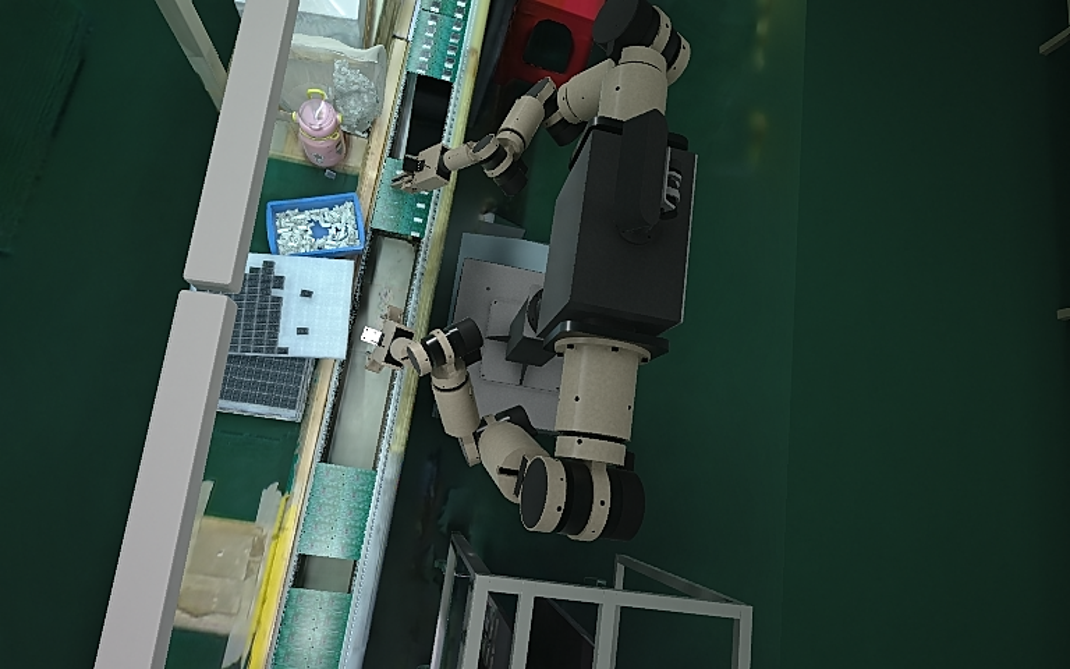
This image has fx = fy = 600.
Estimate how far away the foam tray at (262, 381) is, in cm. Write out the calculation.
Real size: about 11.6 cm
Edge pixels: (258, 413), (266, 357)
Size in pixels = sqrt((266 - 258)^2 + (413 - 357)^2) = 57 px
Depth = focal length * real size / size in pixels = 600 * 11.6 / 57 = 122.1 cm
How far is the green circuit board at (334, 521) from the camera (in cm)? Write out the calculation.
Real size: about 18.2 cm
Edge pixels: (328, 556), (346, 467)
Size in pixels = sqrt((346 - 328)^2 + (556 - 467)^2) = 91 px
Depth = focal length * real size / size in pixels = 600 * 18.2 / 91 = 120.0 cm
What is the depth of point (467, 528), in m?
2.01
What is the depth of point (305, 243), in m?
1.33
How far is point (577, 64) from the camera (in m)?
2.20
